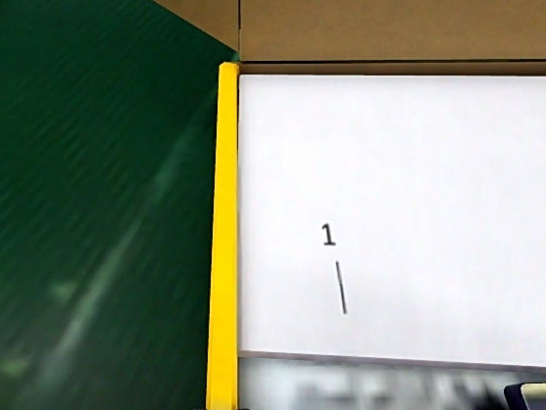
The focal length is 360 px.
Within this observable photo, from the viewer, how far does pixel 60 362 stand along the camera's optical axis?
0.391 feet

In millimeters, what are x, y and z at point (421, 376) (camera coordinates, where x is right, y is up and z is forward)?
(37, -43, 95)

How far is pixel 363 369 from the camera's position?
94 mm

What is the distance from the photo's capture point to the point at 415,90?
0.452 ft

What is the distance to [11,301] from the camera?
0.420ft

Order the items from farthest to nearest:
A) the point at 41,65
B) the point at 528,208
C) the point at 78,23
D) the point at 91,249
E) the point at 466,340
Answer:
the point at 78,23 → the point at 41,65 → the point at 91,249 → the point at 528,208 → the point at 466,340

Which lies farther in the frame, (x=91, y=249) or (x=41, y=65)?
(x=41, y=65)

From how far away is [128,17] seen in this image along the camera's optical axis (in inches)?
8.98

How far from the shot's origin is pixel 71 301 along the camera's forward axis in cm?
13.0

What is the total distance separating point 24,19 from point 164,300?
0.717ft

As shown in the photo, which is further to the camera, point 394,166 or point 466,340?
point 394,166

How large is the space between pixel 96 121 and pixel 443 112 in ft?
0.52

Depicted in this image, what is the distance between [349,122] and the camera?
127 millimetres

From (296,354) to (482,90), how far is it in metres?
0.12

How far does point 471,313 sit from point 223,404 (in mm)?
64

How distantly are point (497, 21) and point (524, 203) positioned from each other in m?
0.06

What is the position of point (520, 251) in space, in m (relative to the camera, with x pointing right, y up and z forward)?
(0.067, -0.013, 0.105)

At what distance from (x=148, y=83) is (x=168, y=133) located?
4.1 centimetres

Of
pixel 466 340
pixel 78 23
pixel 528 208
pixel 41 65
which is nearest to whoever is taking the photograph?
pixel 466 340

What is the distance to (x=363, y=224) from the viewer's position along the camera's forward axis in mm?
106

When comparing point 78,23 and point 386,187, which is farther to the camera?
point 78,23

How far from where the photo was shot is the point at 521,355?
0.09 m

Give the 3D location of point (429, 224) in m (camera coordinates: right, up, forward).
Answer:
(0.044, -0.005, 0.108)
